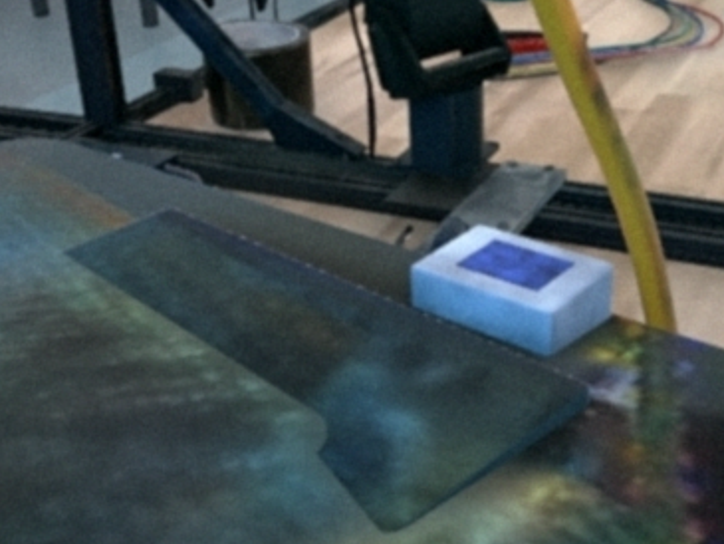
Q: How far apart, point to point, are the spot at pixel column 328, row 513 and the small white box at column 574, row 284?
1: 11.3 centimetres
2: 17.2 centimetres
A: 1
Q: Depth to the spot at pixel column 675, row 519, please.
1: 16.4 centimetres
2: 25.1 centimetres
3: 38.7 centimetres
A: 2
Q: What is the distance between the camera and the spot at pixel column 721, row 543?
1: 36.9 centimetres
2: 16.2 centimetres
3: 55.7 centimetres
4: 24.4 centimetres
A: 4
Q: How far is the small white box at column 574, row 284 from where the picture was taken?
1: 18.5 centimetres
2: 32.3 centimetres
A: 2
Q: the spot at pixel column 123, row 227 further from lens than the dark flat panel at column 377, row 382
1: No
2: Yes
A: 2
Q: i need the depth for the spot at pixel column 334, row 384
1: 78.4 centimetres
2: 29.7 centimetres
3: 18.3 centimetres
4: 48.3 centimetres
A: 2
